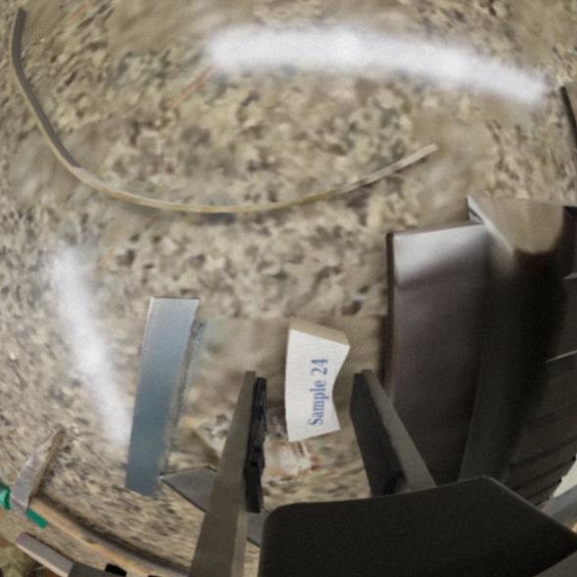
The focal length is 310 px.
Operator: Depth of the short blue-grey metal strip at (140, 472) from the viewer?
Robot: 14.2 centimetres
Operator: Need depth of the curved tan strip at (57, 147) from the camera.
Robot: 8.9 centimetres
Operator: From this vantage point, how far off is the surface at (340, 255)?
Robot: 11.2 centimetres
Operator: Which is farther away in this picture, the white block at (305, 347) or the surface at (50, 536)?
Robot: the surface at (50, 536)
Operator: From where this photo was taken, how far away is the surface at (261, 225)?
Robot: 10.8 centimetres
